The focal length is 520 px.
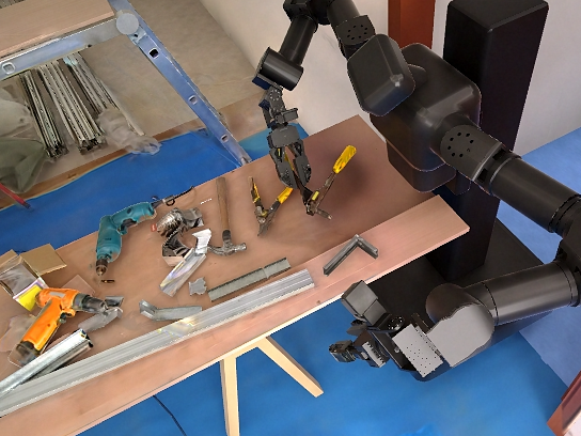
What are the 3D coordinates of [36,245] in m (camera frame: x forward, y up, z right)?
(2.571, -0.135, -1.248)

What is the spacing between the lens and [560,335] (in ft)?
6.21

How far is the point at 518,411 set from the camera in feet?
5.72

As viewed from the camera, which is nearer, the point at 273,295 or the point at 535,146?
the point at 273,295

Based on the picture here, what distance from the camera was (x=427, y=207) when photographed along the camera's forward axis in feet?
4.77

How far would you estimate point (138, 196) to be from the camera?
2.69m

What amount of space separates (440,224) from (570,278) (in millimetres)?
607

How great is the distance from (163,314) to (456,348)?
837 millimetres

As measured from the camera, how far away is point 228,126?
2.88 meters

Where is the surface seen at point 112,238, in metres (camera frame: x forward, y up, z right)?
(1.502, -0.060, -0.512)

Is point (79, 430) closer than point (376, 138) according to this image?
Yes

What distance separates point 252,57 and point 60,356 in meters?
2.32

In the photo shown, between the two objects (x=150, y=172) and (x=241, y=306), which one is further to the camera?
(x=150, y=172)

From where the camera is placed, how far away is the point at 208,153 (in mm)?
2824

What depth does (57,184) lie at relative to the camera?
9.319 feet

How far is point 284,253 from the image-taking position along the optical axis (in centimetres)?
144.6

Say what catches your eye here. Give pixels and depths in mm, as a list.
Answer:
- long silver metal channel (122,358): 1269 mm
- teal electric drill (139,212): 1562 mm
- orange cordless drill (63,309): 1374 mm
- folding metal platform (89,33): 1902 mm

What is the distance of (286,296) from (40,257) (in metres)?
0.72
